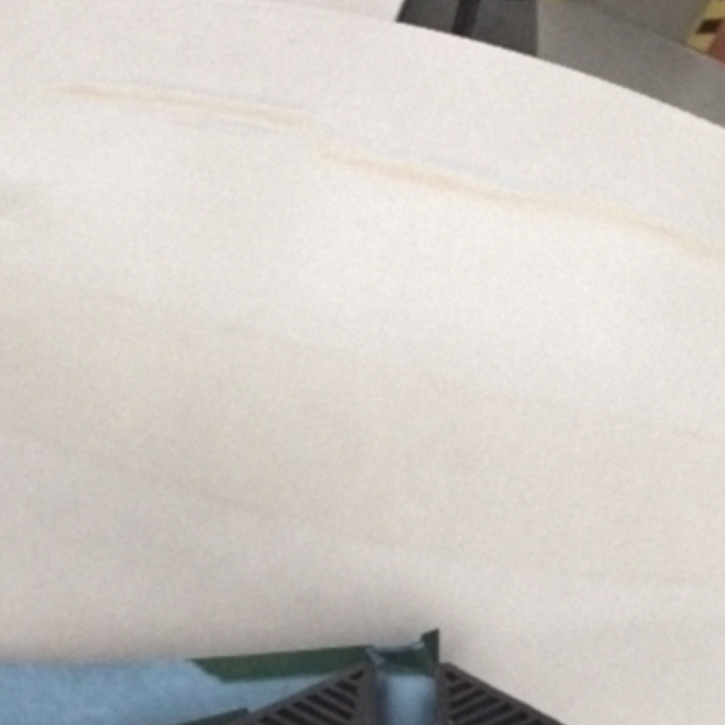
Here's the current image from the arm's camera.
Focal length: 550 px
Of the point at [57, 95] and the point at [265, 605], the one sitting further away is the point at [57, 95].
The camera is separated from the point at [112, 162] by 18 cm.
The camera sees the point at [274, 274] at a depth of 16 cm.
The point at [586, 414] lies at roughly 15 cm from the camera.
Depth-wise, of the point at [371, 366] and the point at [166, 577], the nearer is the point at [166, 577].
